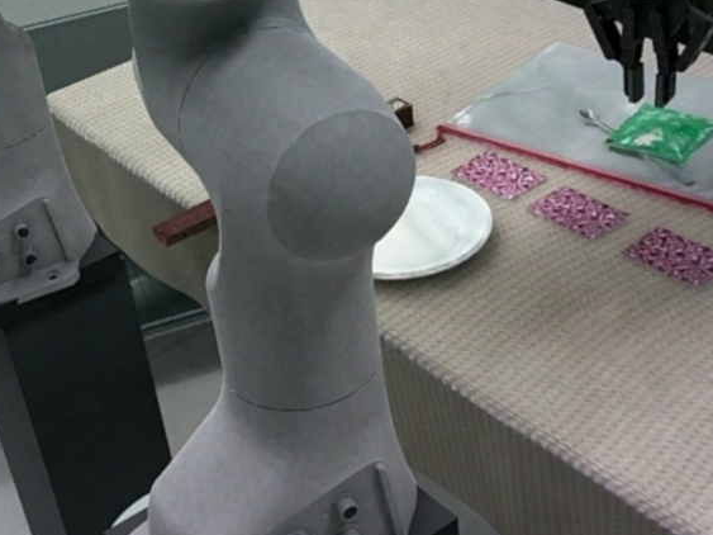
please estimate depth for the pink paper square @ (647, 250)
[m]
1.26m
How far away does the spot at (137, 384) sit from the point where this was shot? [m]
1.43m
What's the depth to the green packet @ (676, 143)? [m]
1.40m
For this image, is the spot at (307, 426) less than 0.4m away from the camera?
no
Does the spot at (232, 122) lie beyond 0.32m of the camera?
yes
